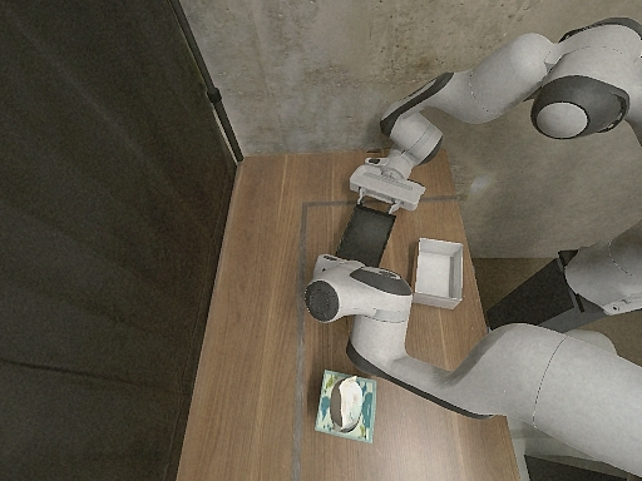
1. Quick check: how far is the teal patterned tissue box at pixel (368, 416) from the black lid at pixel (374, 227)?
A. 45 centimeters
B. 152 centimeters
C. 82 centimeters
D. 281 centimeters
A.
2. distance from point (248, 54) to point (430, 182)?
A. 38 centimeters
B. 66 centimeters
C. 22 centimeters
B.
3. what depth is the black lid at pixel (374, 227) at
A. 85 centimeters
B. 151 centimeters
A.
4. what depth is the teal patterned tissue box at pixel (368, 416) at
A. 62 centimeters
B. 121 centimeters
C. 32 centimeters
A.
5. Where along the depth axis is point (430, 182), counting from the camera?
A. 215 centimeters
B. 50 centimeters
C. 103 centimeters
C.
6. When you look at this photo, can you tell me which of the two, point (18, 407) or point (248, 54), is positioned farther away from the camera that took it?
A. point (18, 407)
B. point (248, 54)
B.
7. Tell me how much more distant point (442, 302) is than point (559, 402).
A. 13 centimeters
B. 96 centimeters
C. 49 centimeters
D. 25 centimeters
C.
